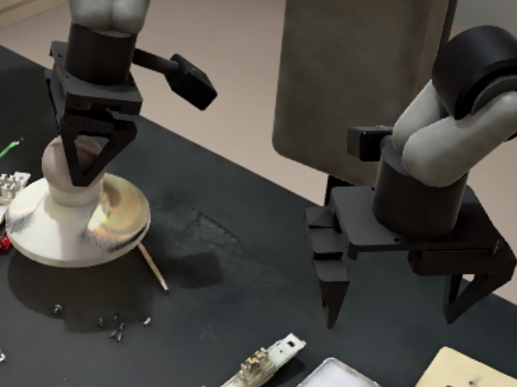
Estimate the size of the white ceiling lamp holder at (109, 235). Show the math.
True span ≈ 13.7 cm
Edge pixels: (5, 227), (150, 215)
Span in pixels = sqrt((150 - 5)^2 + (227 - 215)^2) = 145 px
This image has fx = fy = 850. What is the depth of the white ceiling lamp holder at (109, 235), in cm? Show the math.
Depth = focal length * true span / span in pixels = 850 * 13.7 / 145 = 80.3 cm
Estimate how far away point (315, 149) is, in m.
1.037
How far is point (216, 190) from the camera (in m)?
0.982
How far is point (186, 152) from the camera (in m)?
1.043
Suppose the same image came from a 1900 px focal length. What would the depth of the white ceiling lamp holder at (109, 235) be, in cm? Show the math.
Depth = focal length * true span / span in pixels = 1900 * 13.7 / 145 = 179.5 cm
